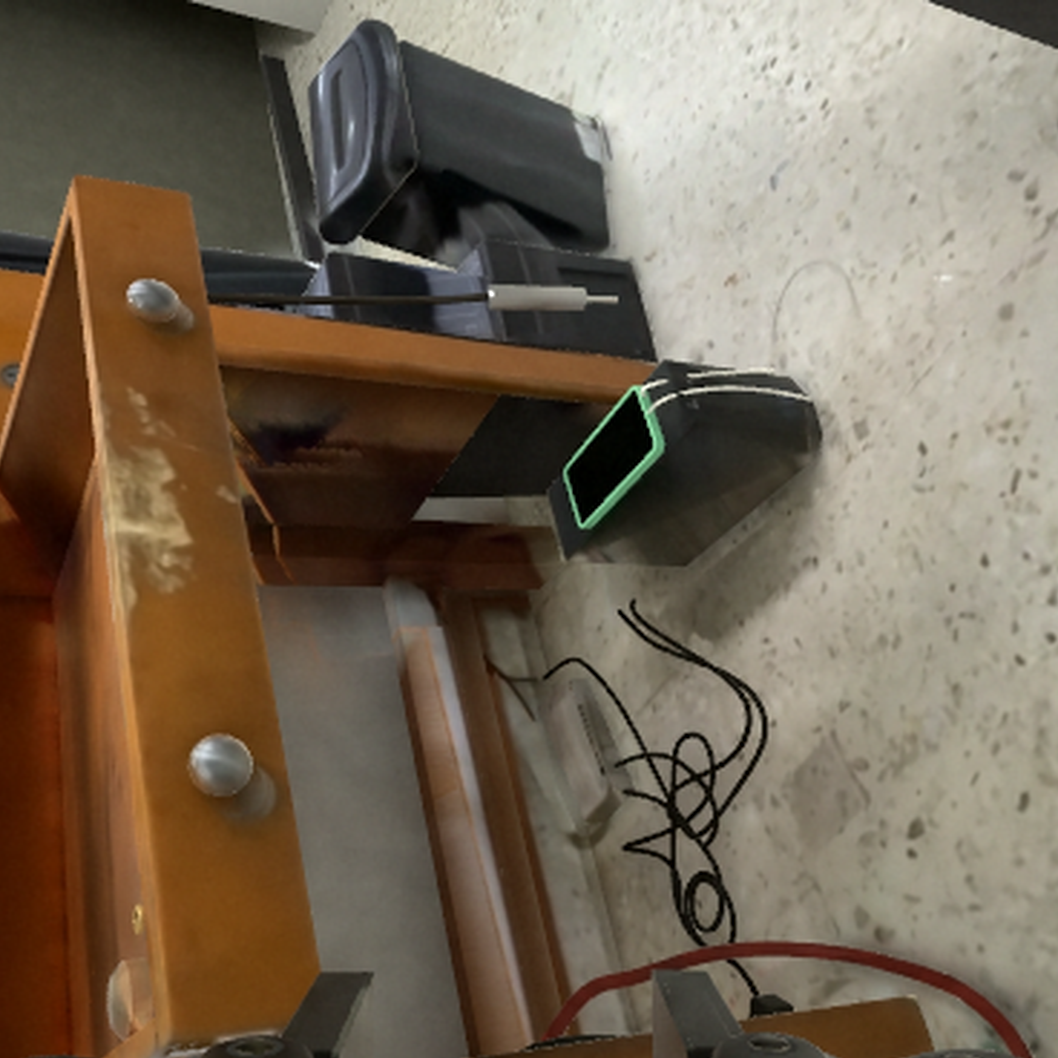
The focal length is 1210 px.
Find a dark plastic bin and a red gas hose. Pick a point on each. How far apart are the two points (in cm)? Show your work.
Dark plastic bin: pixel (372, 104), depth ≈ 129.9 cm
Red gas hose: pixel (984, 1013), depth ≈ 98.1 cm
Difference in the image plane ≈ 100.8 cm
Depth difference = 129.9 − 98.1 = 31.8 cm
Distance = √(difference in the image plane² + depth difference²) = √(100.8² + 31.8²) = 105.7 cm
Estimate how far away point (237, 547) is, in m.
0.653
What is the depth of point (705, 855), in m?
1.314
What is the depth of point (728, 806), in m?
1.284
